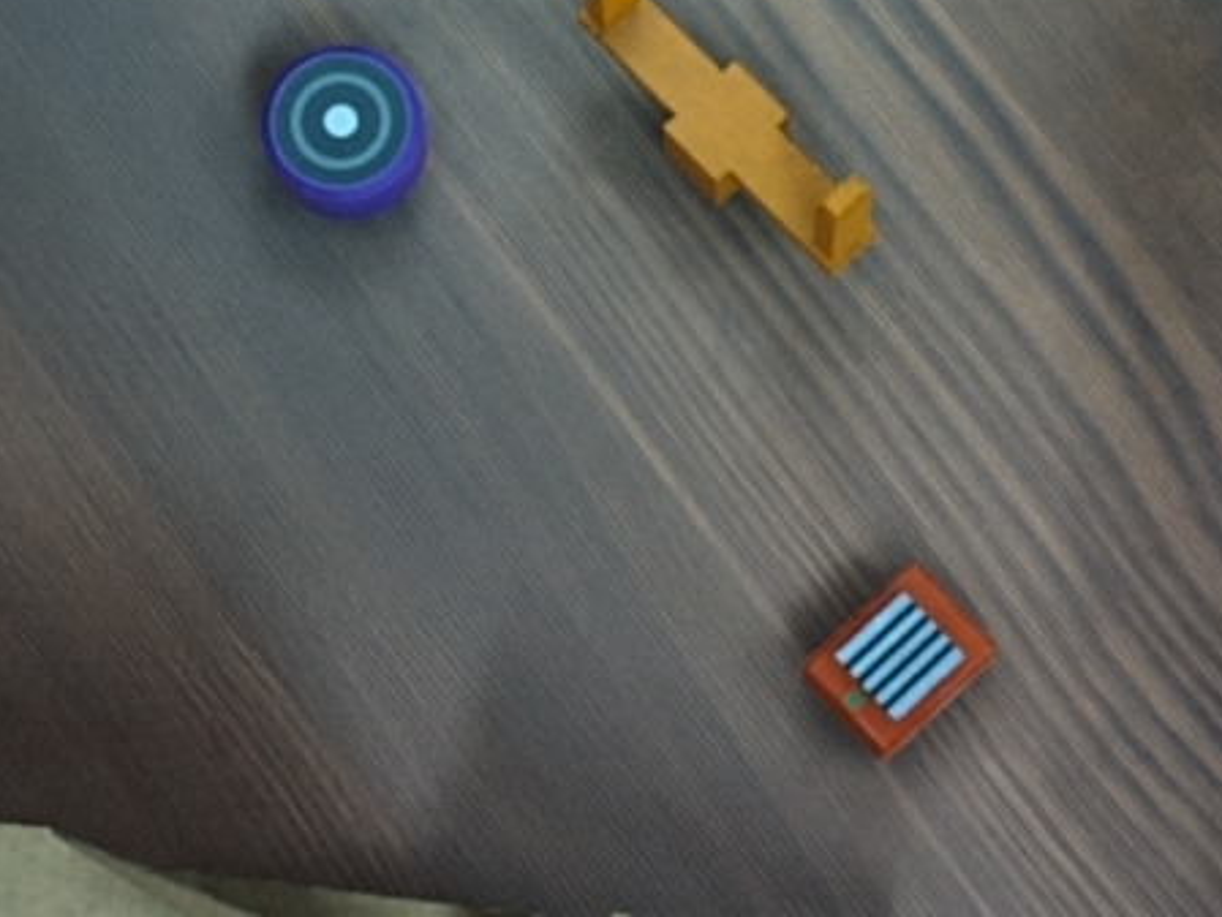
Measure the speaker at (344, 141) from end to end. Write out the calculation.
Actual size ≈ 5.0 cm
Edges: (344, 46), (344, 219)
Size in the image = 219 - 46 = 173 px
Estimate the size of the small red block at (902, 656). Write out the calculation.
Actual size ≈ 4.5 cm
Edges: (838, 717), (957, 606)
Size in the image = √((957 - 838)² + (717 - 606)²) = 163 px
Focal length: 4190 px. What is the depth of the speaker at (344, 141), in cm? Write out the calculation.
Distance from the camera = focal length × actual size / size in the image = 4190 × 5.0 / 173 = 121.1 cm
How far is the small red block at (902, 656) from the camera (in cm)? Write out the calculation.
Distance from the camera = focal length × actual size / size in the image = 4190 × 4.5 / 163 = 115.7 cm
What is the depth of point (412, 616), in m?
1.178
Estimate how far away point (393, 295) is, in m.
1.200
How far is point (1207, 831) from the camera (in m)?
1.161
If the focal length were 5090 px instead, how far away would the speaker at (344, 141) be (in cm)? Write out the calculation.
Distance from the camera = focal length × actual size / size in the image = 5090 × 5.0 / 173 = 147.1 cm
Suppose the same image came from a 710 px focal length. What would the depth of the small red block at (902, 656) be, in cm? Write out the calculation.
Distance from the camera = focal length × actual size / size in the image = 710 × 4.5 / 163 = 19.6 cm
